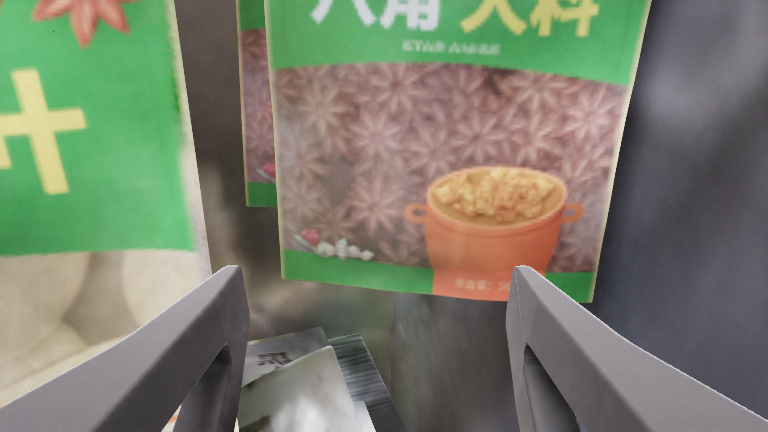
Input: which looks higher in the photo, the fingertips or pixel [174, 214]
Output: pixel [174, 214]
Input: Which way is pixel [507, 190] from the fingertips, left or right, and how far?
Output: right by 4.6 centimeters
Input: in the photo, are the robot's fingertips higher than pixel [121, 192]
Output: no
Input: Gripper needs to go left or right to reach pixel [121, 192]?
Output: left
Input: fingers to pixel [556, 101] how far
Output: about 12.2 centimeters
